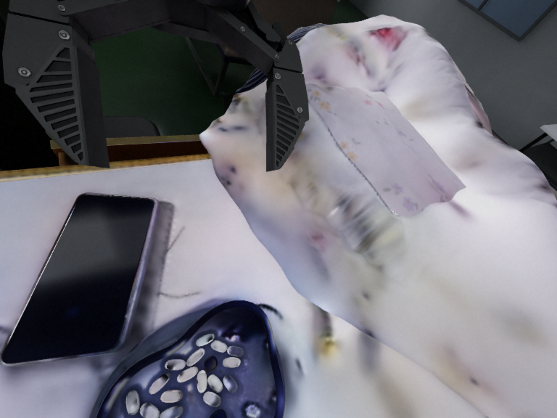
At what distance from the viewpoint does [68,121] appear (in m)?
0.144

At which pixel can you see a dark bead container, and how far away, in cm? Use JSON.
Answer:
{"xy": [265, 361], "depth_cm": 23.6}

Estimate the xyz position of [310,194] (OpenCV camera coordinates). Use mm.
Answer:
(51, -20, 294)

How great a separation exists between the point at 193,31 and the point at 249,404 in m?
0.322

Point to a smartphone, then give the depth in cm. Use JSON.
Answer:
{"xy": [105, 228], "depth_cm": 26.3}

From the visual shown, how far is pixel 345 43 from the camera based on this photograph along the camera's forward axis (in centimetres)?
37.8

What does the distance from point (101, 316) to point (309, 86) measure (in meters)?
0.353

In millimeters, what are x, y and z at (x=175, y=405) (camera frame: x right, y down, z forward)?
(-82, 169, 207)

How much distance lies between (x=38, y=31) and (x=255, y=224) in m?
0.235

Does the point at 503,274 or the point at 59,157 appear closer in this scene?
the point at 503,274

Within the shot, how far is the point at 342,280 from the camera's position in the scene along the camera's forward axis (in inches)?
11.15

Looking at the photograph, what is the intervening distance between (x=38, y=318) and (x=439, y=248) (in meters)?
0.415

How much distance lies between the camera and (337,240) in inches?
11.58

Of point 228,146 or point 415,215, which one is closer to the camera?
point 415,215

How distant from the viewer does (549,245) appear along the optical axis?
0.243 metres

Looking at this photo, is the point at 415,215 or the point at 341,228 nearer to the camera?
the point at 415,215

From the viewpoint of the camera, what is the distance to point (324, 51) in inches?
15.07

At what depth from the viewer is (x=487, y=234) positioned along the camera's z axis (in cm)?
26.4

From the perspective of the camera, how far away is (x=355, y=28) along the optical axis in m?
0.409
